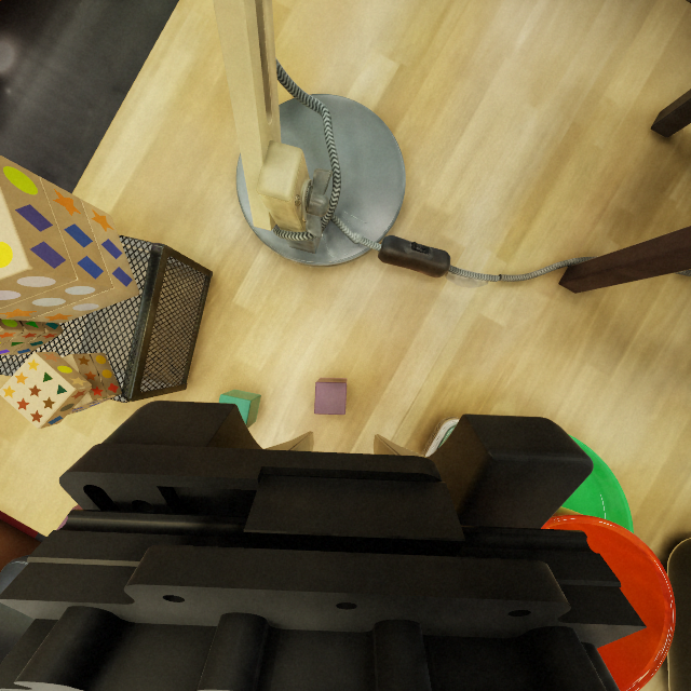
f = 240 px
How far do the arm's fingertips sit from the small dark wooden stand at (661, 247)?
0.230 meters.
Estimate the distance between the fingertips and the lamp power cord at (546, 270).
0.226 meters.
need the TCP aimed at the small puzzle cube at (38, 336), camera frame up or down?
Up.
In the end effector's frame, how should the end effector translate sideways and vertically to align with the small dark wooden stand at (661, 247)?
Right: 0.195 meters, then up: 0.109 meters.
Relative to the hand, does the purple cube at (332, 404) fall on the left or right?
Left.
